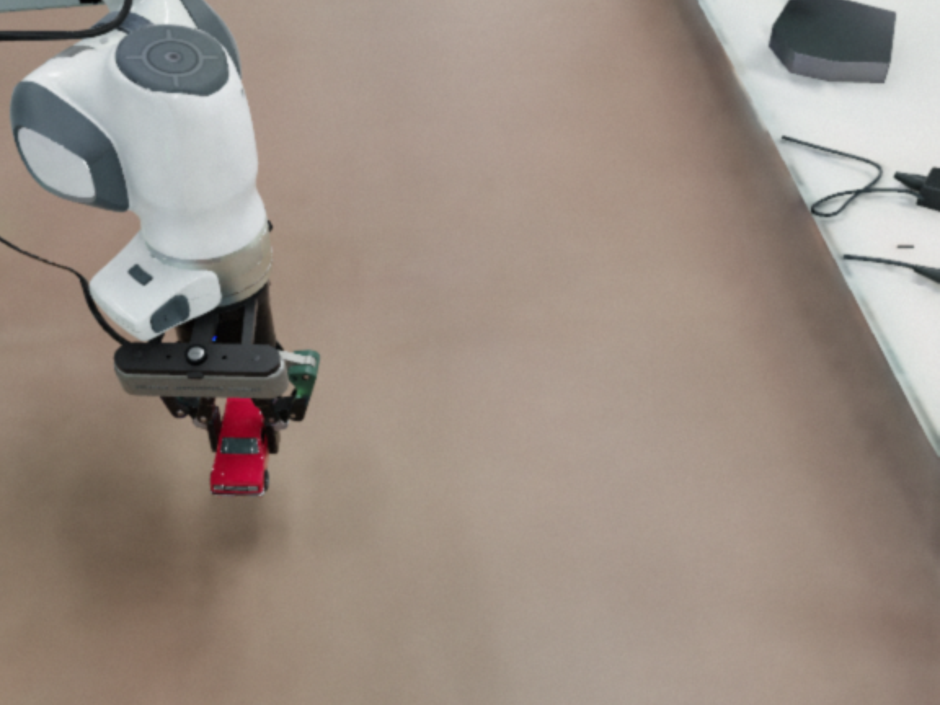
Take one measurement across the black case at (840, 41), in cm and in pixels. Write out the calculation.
Physical size: about 15.7 cm
Opposite edges: (772, 25), (892, 53)
Size in pixels = sqrt((892 - 772)^2 + (53 - 25)^2) = 123 px
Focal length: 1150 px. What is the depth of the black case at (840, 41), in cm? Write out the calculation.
Distance from the camera = focal length * physical size / size in pixels = 1150 * 15.7 / 123 = 146.8 cm
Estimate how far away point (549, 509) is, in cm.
101.9
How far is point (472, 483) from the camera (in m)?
1.04
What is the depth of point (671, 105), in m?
1.45
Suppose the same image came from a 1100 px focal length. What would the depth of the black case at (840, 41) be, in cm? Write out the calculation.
Distance from the camera = focal length * physical size / size in pixels = 1100 * 15.7 / 123 = 140.4 cm
